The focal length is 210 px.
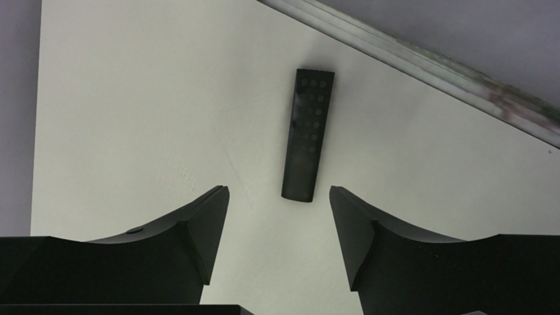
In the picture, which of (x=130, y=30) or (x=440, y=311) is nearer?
(x=440, y=311)

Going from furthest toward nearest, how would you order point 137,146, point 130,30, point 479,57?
1. point 137,146
2. point 130,30
3. point 479,57

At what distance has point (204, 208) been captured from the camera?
0.11 m

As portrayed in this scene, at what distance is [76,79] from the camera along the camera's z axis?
0.28m

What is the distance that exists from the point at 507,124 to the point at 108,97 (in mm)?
468

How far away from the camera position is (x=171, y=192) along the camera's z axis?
0.30 metres

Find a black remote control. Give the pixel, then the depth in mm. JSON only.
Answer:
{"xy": [314, 95], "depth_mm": 218}

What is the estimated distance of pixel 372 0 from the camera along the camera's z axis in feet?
0.66

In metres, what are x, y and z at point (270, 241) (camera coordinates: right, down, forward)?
(-0.014, 0.121, 0.298)

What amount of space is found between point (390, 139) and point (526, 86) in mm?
149

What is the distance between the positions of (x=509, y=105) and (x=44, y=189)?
682mm

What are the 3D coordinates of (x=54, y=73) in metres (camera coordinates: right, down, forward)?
(-0.308, -0.116, 0.284)

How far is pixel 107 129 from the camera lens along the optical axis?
0.966ft

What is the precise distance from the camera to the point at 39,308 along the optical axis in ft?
0.11

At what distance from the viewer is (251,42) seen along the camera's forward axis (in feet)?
0.75

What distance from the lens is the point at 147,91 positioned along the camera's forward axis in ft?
0.88

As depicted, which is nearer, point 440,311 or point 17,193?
point 440,311

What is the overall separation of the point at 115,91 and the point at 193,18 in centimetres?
14.6
